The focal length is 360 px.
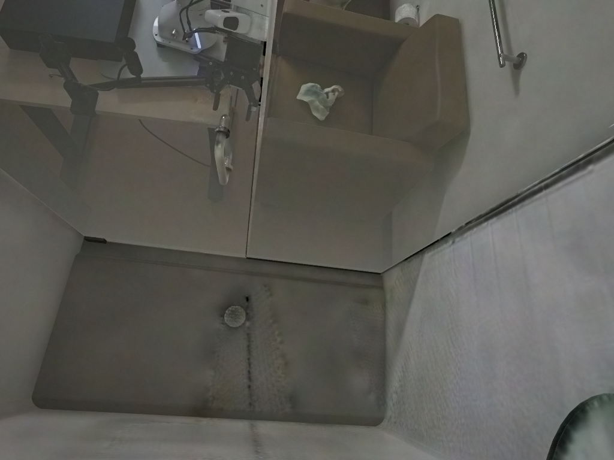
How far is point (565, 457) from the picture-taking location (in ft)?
2.040

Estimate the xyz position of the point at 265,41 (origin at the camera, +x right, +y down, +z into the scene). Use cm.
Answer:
(-8.9, -40.3, 76.5)

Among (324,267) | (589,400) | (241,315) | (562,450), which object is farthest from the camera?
(324,267)

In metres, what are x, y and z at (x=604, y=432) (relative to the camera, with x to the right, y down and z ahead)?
(0.537, 0.367, 0.649)

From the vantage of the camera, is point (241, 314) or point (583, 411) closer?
point (583, 411)

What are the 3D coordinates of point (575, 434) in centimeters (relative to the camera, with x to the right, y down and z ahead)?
(47.8, 36.4, 63.9)

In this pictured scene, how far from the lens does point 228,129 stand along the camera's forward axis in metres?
0.813

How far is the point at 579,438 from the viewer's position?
2.091ft

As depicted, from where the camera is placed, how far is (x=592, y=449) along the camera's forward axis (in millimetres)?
635

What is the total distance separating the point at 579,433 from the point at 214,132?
3.026 feet

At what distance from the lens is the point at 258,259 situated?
1.873m

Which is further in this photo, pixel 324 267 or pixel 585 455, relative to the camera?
pixel 324 267

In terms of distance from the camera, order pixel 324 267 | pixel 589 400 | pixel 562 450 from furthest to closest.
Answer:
pixel 324 267, pixel 589 400, pixel 562 450

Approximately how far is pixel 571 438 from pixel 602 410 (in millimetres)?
90

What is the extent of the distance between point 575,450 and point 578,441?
0.015m

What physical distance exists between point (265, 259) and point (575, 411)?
4.663 feet

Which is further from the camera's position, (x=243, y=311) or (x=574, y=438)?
(x=243, y=311)

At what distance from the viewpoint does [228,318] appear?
1.724m

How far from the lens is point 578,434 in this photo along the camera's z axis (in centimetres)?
63.9

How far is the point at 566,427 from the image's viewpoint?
2.100ft

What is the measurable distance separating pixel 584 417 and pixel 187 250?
1.632 m

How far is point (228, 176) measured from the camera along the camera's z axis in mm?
1000

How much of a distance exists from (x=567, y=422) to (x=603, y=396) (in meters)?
0.096
